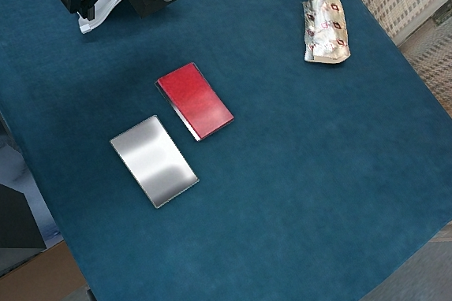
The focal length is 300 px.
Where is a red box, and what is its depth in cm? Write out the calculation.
Position in the image: (203, 111)
Endpoints: (173, 70), (215, 131)
Span in pixels = √((215 - 173)² + (131 - 70)²) = 74 px
Physical span ≈ 12.3 cm
Distance from the camera = focal length · physical span / span in pixels = 300 · 12.3 / 74 = 49.9 cm
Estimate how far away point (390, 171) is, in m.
0.545
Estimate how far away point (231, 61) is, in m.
0.535
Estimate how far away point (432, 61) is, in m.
0.658
